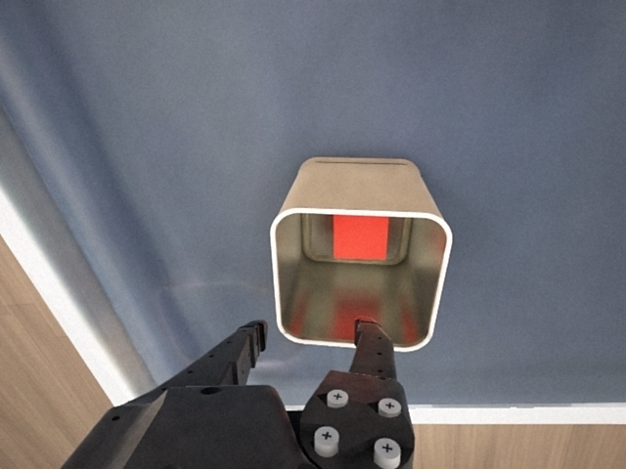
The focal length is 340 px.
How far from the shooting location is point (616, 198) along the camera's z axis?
198 millimetres

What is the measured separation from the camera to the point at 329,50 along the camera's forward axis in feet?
0.588

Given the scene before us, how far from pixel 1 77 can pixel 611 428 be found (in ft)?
6.339

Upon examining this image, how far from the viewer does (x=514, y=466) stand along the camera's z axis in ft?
4.876

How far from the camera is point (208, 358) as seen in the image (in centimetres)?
10.8

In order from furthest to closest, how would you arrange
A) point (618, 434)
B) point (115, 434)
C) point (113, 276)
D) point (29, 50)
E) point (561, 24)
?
point (618, 434) → point (113, 276) → point (29, 50) → point (561, 24) → point (115, 434)

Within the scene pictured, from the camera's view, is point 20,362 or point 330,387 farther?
point 20,362

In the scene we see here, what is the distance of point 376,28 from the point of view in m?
0.172

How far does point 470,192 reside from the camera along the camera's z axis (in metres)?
0.206

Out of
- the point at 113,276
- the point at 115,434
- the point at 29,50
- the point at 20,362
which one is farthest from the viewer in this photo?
the point at 20,362

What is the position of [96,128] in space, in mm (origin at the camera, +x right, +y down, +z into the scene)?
(-137, -67, 214)

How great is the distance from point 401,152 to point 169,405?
17.6 centimetres

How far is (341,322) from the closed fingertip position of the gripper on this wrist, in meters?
0.044

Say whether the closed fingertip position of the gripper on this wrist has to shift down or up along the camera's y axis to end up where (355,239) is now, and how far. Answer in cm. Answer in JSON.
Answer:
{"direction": "up", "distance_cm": 3.6}

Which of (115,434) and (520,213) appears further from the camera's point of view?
(520,213)

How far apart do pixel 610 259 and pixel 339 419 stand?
243mm

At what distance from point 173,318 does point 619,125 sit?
32.5cm

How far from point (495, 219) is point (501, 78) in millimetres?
82

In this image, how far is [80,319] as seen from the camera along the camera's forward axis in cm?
25.3

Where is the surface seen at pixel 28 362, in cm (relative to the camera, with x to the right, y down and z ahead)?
(-128.7, 57.8, 153.2)

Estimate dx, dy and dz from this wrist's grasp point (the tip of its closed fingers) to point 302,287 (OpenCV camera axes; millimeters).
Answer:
(0, -7, 62)

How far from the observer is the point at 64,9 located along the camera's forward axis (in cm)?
18.4

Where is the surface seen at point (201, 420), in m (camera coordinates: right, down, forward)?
(-0.020, 0.034, 0.061)

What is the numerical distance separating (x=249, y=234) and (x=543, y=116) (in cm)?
18.8

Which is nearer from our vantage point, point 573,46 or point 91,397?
point 573,46

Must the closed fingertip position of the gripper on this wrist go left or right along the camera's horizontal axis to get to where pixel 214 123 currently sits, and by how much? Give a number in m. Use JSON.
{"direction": "left", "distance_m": 0.053}

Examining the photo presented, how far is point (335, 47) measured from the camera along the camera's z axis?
178 mm
